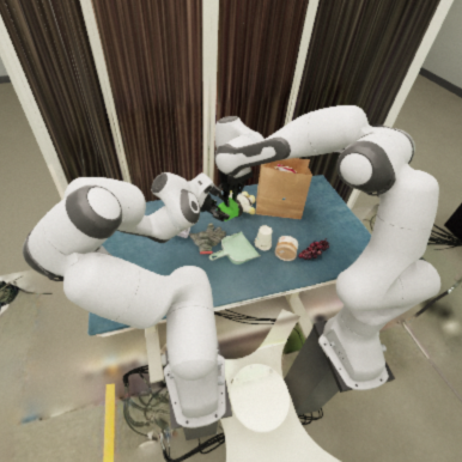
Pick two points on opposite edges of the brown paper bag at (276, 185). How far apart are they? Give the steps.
Actual size ≈ 20.6 cm
Edges: (258, 184), (308, 189)
Size in pixels = √((308 − 258)² + (189 − 184)²) = 50 px
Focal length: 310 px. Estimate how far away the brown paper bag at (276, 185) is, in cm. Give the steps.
Depth = focal length × actual size ÷ size in pixels = 310 × 20.6 ÷ 50 = 127.7 cm
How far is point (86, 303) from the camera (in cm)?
52.8
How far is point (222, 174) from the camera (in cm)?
109.1
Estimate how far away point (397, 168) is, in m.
0.637
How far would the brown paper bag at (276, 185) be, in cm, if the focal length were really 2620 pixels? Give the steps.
Depth = focal length × actual size ÷ size in pixels = 2620 × 20.6 ÷ 50 = 1079.4 cm
